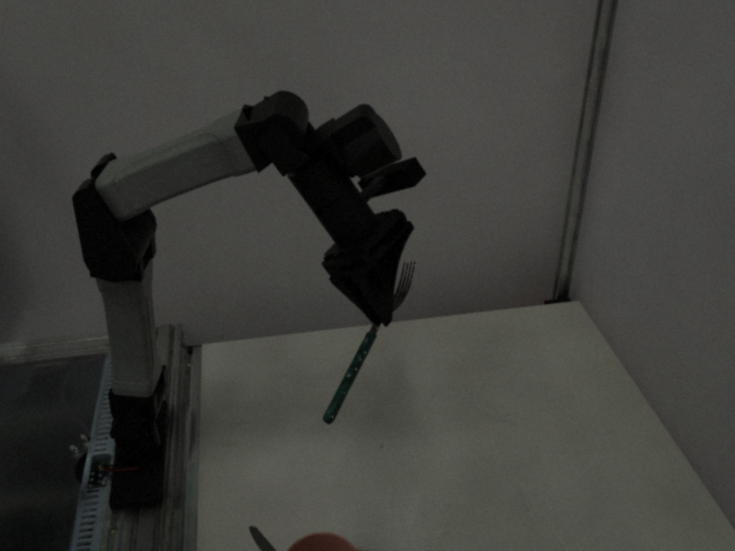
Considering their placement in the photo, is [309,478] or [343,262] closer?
[343,262]

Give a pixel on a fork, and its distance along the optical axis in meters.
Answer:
(348, 376), 0.840 meters

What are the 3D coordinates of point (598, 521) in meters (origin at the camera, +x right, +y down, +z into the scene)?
(0.310, 0.332, 1.011)

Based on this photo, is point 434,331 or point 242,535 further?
point 434,331

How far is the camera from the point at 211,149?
2.606ft

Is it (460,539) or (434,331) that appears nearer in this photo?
(460,539)

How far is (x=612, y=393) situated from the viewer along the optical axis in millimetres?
1212

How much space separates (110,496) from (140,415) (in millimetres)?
131

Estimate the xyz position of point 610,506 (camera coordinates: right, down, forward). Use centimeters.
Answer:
(33.3, 31.7, 103.2)

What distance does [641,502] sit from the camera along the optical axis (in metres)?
1.04

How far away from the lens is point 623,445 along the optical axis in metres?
1.12

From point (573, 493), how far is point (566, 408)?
167 millimetres

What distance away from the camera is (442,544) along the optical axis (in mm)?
985

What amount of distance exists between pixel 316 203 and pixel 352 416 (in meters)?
0.47

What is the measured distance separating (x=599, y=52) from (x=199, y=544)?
950 mm

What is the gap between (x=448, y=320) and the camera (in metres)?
1.37

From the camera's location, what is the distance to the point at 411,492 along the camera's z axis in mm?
1055

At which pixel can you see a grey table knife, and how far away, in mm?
(262, 543), 766 mm

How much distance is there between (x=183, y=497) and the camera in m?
1.07
